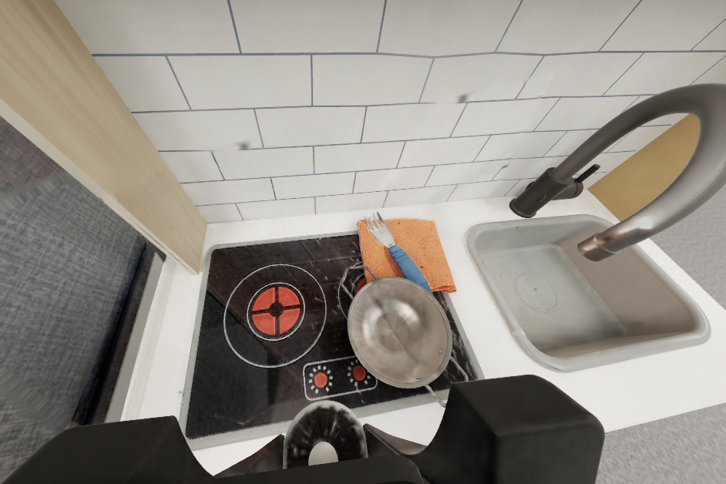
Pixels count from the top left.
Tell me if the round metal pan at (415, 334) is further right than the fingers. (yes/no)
Yes

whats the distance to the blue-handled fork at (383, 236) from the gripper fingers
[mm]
The fingertips are 211 mm from the blue-handled fork at (383, 236).

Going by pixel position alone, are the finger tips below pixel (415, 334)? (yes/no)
Yes.

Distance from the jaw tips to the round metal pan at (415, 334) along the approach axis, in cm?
10.1 cm along the approach axis.

